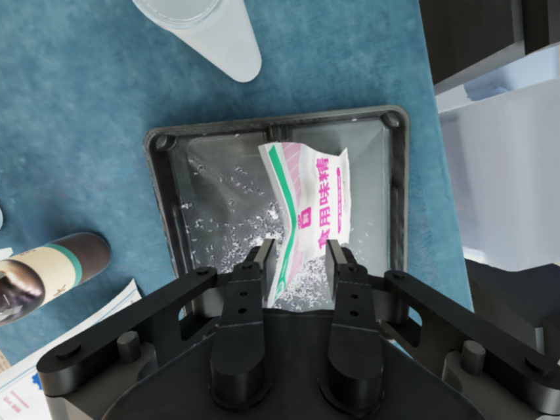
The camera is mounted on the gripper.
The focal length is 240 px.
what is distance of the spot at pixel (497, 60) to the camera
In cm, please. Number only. 32.1
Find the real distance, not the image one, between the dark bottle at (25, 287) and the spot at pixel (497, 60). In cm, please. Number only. 62.3
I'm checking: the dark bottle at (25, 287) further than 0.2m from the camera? yes
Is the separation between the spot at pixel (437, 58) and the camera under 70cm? yes
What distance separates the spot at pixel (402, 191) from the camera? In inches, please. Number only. 9.9
